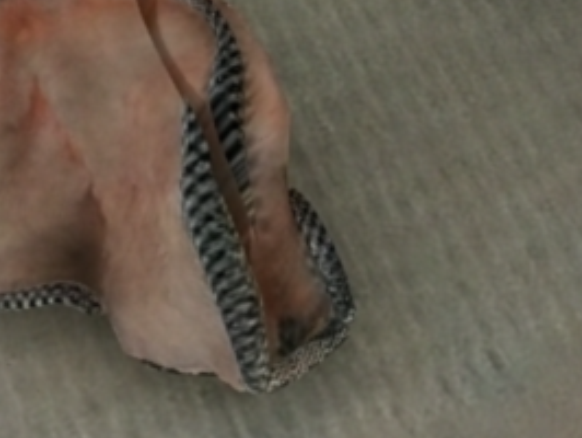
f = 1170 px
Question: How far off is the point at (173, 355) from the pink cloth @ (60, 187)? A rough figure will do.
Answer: Around 2 inches

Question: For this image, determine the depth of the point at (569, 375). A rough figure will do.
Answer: Around 13 inches

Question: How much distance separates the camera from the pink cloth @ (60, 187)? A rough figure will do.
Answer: Around 12 inches

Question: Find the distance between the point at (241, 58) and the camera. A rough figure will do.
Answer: Around 11 inches

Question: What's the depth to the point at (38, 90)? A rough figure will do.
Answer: Around 12 inches

